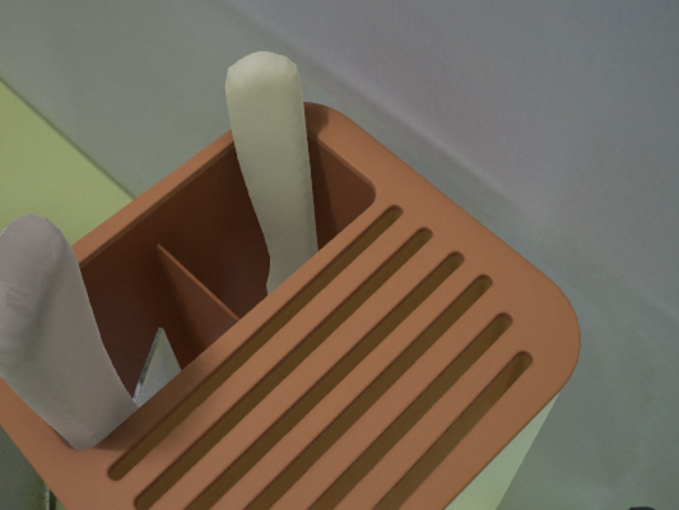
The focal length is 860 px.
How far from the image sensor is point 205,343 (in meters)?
0.34

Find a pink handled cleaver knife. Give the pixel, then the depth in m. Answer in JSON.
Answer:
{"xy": [22, 274], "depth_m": 0.173}

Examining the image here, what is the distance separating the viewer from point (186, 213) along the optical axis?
291mm

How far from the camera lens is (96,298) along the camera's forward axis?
11.10 inches

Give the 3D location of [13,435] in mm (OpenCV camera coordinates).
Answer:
(-90, 50, 235)

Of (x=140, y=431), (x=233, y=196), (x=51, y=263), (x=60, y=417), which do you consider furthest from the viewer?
(x=233, y=196)

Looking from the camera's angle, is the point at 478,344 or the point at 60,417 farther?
the point at 478,344

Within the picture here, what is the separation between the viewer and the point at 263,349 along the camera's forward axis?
24.7 centimetres

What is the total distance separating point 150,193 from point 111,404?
74 mm

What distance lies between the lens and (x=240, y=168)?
0.980 feet

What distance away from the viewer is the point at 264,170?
0.28 meters

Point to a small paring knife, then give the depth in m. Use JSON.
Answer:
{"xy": [282, 157], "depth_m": 0.282}

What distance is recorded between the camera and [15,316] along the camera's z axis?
17.2cm

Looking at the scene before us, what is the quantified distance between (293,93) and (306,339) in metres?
0.08

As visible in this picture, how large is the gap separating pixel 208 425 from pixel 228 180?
0.10 m

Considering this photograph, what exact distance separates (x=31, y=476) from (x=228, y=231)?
0.19 meters

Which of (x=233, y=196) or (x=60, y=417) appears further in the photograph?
(x=233, y=196)

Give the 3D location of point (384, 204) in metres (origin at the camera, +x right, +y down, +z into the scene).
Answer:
(0.014, -0.016, 0.271)

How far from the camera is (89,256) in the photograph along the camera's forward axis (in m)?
0.27
